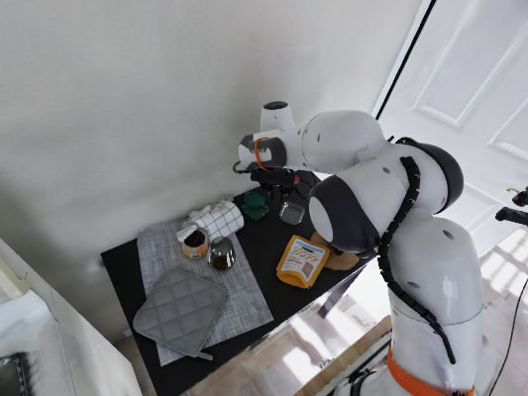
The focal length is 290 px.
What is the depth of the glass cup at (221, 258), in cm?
87.8
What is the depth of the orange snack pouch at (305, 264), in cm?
97.2
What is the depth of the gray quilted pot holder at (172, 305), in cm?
81.3
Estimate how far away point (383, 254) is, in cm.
35.1
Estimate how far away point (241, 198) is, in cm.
115.7
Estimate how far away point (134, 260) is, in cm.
93.2
